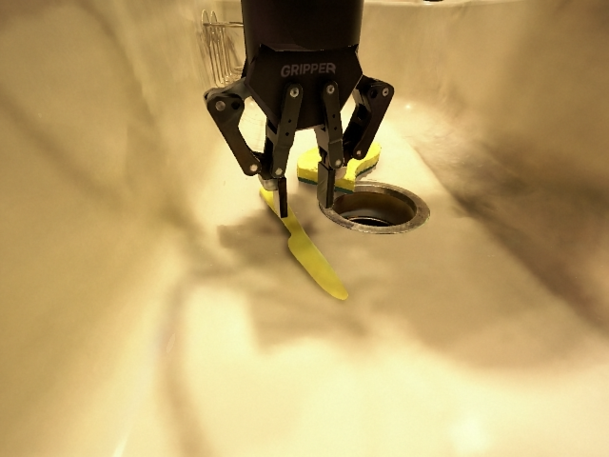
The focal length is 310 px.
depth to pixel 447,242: 26.4 centimeters
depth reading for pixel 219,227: 26.5 centimeters
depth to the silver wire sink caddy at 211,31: 36.8 centimeters
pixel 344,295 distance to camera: 20.4 centimeters
